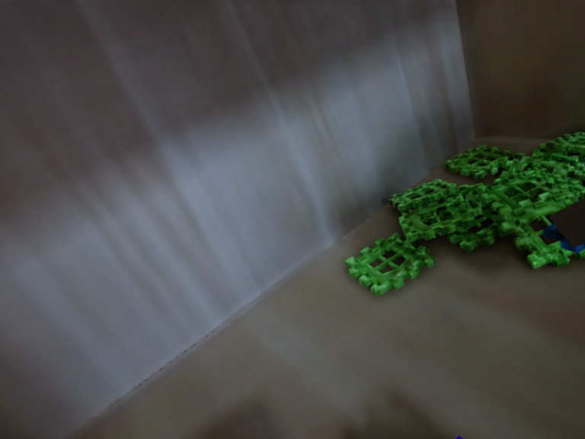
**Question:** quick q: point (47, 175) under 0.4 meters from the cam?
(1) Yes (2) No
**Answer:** (1)

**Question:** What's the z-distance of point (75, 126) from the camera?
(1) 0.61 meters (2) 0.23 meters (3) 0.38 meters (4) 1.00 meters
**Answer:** (2)

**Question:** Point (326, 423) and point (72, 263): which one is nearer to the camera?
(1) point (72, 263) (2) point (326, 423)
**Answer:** (2)

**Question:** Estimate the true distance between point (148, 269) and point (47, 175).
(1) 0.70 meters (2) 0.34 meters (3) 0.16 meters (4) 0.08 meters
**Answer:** (4)

